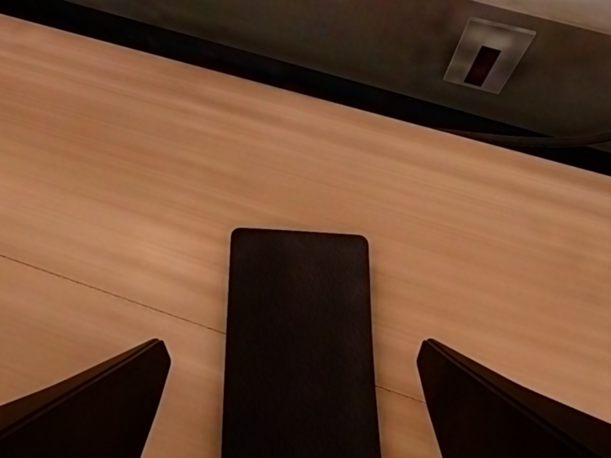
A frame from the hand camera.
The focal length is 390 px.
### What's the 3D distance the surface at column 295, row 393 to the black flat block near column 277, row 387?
Roughly 0.7 cm

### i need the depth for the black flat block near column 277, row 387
Roughly 13.6 cm

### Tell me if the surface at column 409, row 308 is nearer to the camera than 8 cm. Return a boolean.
False

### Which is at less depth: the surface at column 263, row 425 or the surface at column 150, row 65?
The surface at column 263, row 425

